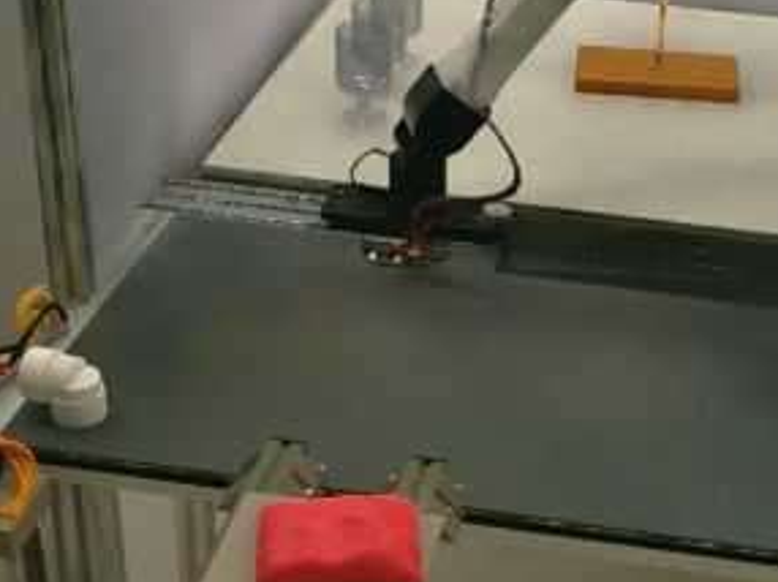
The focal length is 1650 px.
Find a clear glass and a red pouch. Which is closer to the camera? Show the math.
Clear glass: at (352, 42), depth: about 192.9 cm
Red pouch: at (292, 553), depth: about 121.5 cm
Depths: 121.5 < 192.9
Closer: red pouch
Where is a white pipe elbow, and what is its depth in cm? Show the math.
Location: (66, 398)
Edge pixels: (23, 356), (102, 415)
Size in the image = sqrt((102 - 23)^2 + (415 - 356)^2) = 99 px
Real size: about 8.2 cm
Distance from the camera = focal length * real size / size in the image = 1650 * 8.2 / 99 = 136.7 cm
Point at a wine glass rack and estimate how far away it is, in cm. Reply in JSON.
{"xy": [654, 63], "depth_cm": 216.0}
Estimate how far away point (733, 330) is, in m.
1.627
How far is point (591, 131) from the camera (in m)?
2.022
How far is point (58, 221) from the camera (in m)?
1.547
